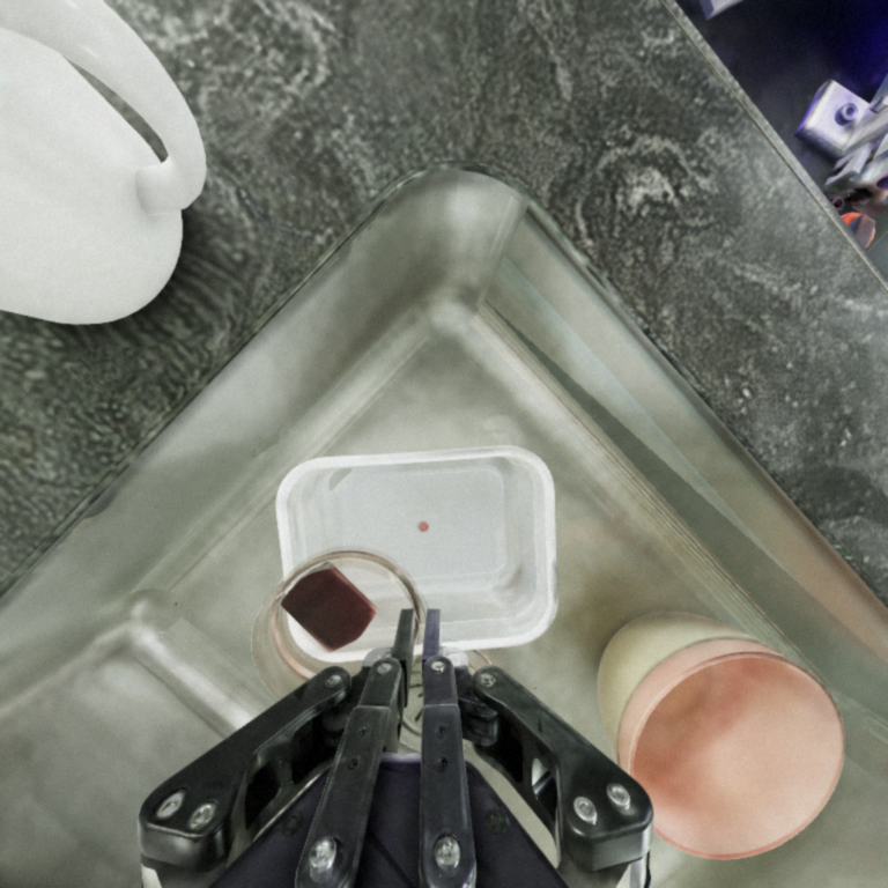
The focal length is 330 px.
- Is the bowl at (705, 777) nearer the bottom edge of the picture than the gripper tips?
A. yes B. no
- A
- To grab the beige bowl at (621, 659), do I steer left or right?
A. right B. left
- A
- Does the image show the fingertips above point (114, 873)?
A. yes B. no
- A
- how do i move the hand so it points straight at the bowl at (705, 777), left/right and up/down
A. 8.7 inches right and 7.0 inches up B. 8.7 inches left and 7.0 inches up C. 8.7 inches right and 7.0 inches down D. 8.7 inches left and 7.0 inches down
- C
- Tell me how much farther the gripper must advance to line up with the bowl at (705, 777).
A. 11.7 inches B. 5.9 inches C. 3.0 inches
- C
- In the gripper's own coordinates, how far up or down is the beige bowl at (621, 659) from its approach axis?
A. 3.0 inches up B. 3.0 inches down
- B
